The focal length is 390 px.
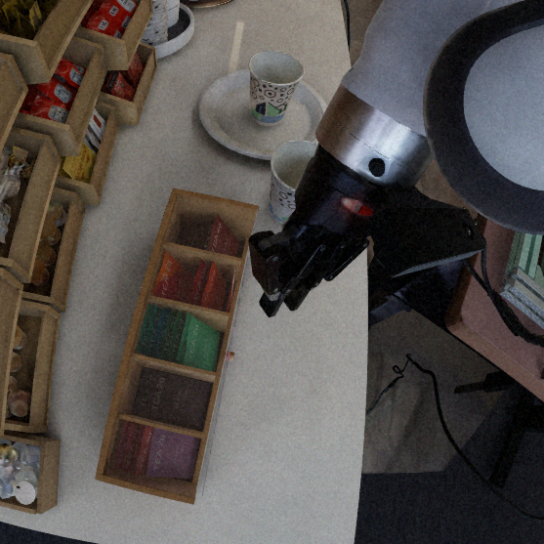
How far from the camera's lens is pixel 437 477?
1316mm

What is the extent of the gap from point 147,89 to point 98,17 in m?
0.19

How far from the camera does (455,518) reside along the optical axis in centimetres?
126.3

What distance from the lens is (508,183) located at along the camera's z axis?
0.13 meters

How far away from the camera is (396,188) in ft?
0.89

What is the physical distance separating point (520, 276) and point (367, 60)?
446mm

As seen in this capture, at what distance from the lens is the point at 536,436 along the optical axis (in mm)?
1452

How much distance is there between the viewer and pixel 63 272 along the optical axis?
19.30 inches

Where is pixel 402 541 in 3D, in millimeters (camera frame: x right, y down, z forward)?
(533, 1009, 1202)

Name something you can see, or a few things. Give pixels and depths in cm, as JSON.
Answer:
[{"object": "paper cup", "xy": [266, 99], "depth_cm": 58.7}, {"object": "tea bag box", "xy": [168, 350], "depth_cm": 40.6}]

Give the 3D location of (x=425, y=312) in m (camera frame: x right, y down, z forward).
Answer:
(0.450, 0.106, 1.091)

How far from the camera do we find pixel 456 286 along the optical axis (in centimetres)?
58.9

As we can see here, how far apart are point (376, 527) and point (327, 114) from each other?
1456 millimetres

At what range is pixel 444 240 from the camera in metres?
0.26

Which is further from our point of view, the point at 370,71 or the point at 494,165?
the point at 370,71

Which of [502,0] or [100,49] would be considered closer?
[502,0]

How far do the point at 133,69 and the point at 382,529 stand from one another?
1.59 m

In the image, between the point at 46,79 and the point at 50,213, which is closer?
the point at 46,79
